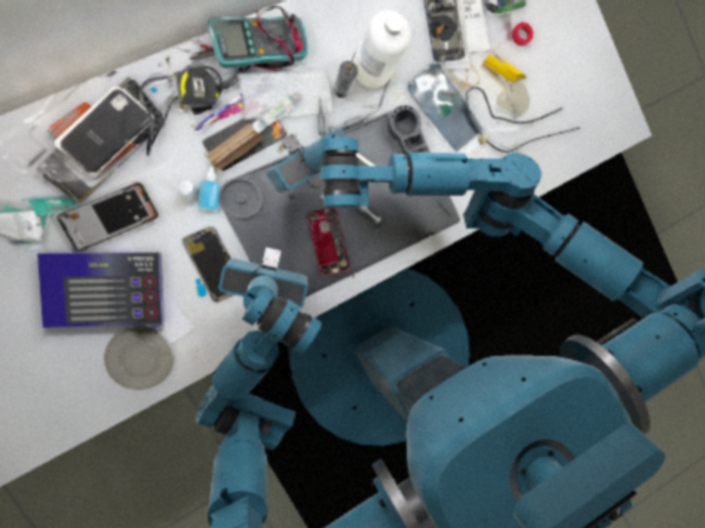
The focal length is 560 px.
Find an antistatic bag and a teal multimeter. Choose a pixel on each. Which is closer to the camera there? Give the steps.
Antistatic bag: pixel (444, 110), depth ~ 124.3 cm
Teal multimeter: pixel (270, 42), depth ~ 110.6 cm
Depths: 110.6 < 124.3
Closer to the camera: teal multimeter
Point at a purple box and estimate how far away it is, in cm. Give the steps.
Position in the image: (129, 275)
Opposite edges: (99, 252), (102, 325)
Span in pixels = sqrt((102 - 99)**2 + (325 - 252)**2) = 73 px
Physical span ~ 14.0 cm
Depth = focal length * physical span / span in pixels = 560 * 14.0 / 73 = 107.4 cm
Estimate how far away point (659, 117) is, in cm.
226.3
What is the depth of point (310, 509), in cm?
195.3
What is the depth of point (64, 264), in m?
1.05
